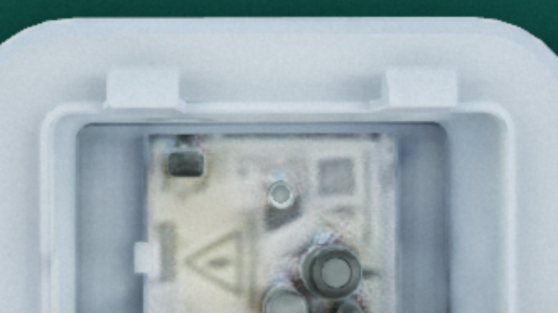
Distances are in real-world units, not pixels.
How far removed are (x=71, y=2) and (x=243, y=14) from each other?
0.112ft

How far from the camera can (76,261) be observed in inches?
7.09

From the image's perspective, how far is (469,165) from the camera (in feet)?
0.57

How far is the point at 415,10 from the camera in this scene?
0.20 m

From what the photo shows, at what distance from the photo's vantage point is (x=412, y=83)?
14.6cm

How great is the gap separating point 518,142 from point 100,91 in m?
0.07

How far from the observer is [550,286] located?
0.16 m

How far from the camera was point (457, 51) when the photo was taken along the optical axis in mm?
162

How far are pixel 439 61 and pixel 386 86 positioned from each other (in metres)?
0.02

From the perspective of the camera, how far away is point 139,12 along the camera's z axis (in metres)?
0.19

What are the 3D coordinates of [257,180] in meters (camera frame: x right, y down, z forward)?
(-0.004, 0.004, 0.176)

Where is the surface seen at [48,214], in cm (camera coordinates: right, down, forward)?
(-3.6, 0.9, 14.8)

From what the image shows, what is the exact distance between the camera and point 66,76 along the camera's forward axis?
0.511ft

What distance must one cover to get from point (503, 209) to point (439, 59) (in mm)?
27

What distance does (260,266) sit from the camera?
0.575 ft

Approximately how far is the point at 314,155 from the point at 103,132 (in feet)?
0.13

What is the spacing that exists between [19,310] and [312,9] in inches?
3.27

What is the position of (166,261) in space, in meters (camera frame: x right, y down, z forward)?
(-0.021, 0.019, 0.174)
